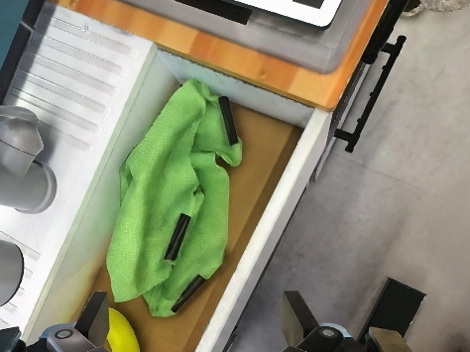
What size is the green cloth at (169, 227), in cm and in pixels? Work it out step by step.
Physical size ≈ 24.7 cm
Opposite edges: (154, 316), (195, 78)
Size in the image = sqrt((195 - 154)^2 + (316 - 78)^2) = 242 px
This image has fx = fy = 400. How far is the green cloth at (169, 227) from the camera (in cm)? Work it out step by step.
Depth = focal length * physical size / size in the image = 400 * 24.7 / 242 = 40.8 cm
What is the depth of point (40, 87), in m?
0.367
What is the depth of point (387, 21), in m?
0.342
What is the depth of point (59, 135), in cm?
36.1
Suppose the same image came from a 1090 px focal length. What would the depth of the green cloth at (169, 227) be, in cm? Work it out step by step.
Depth = focal length * physical size / size in the image = 1090 * 24.7 / 242 = 111.3 cm
